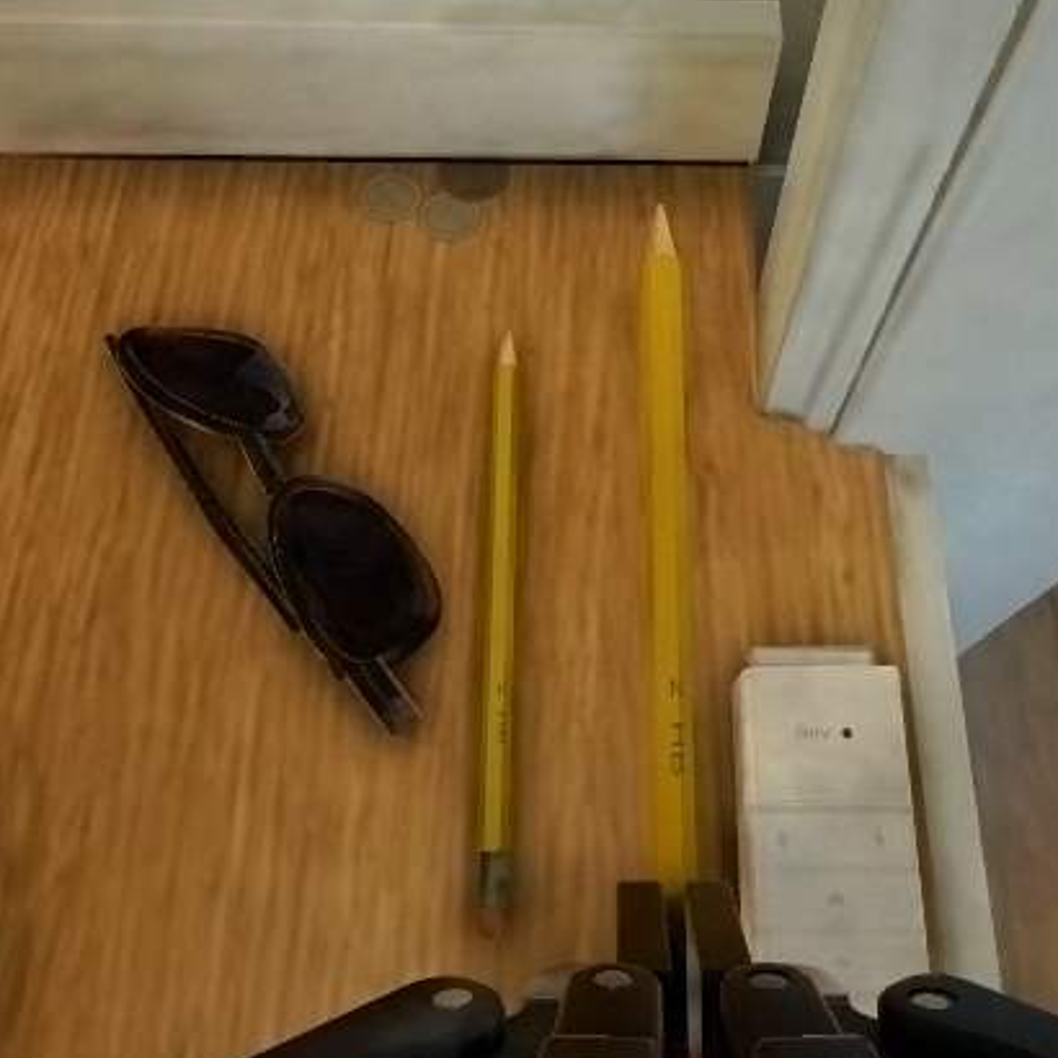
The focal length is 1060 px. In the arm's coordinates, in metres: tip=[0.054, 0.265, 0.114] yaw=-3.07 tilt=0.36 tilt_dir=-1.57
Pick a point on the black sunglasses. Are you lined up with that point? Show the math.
Black sunglasses: pixel (347, 610)
Spot straight below the gripper: (642, 944)
Gap right in the image ~ -0.080 m
Gap up in the image ~ 0.083 m
Image right, in the arm's axes = (cos(yaw), sin(yaw)) = (cos(-3.07), sin(-3.07)) = (-0.997, -0.072)
Image up, in the arm's axes = (-sin(yaw), cos(yaw)) = (0.072, -0.997)
Move = gap right * image right + gap up * image up = -0.080 * (-0.997, -0.072) + 0.083 * (0.072, -0.997) = (0.086, -0.077) m
Goal = tip + move = (0.054, 0.265) + (0.086, -0.077) = (0.140, 0.188) m
Length of the move = sqrt(0.086**2 + (-0.077)**2) = 0.115 m
Lined up (within 0.02 m)? 0.115 >= 0.02, so no
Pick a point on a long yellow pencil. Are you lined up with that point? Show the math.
Long yellow pencil: pixel (499, 790)
Spot straight below the gripper: (642, 944)
Gap right in the image ~ -0.038 m
Gap up in the image ~ 0.036 m
Image right, in the arm's axes = (cos(yaw), sin(yaw)) = (cos(-3.07), sin(-3.07)) = (-0.997, -0.072)
Image up, in the arm's axes = (-sin(yaw), cos(yaw)) = (0.072, -0.997)
Move = gap right * image right + gap up * image up = -0.038 * (-0.997, -0.072) + 0.036 * (0.072, -0.997) = (0.040, -0.033) m
Goal = tip + move = (0.054, 0.265) + (0.040, -0.033) = (0.094, 0.232) m
Length of the move = sqrt(0.040**2 + (-0.033)**2) = 0.052 m
Lined up (within 0.02 m)? 0.052 >= 0.02, so no
